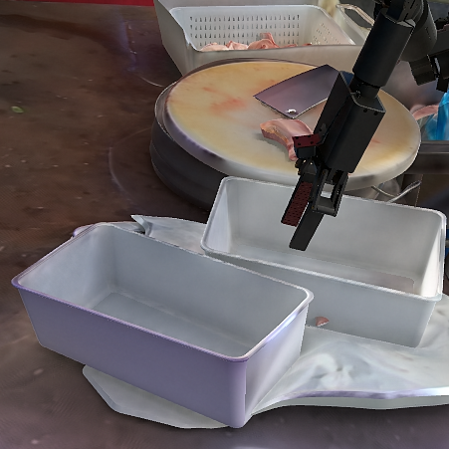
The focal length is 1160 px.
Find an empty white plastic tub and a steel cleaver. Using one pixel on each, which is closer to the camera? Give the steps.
Empty white plastic tub: pixel (129, 327), depth ≈ 136.1 cm
Steel cleaver: pixel (317, 91), depth ≈ 198.4 cm
Compare the depths: 136.1 < 198.4
Closer to the camera: empty white plastic tub
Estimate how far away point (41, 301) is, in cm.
142.7
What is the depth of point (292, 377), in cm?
144.3
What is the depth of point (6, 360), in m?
1.474
